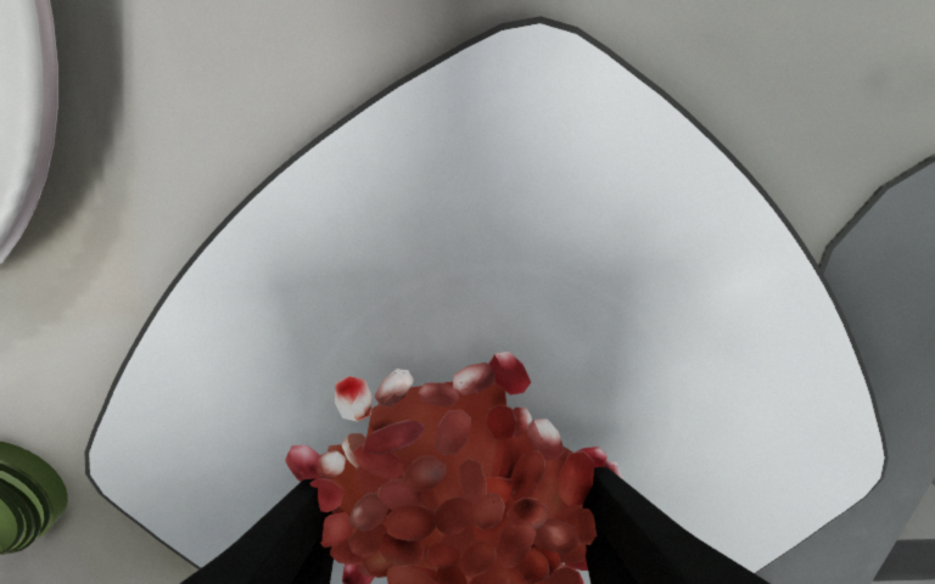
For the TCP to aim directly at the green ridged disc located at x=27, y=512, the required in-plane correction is 0.128 m to the left and 0.033 m down.
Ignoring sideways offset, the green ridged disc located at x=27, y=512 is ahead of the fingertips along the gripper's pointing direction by 0.026 m.
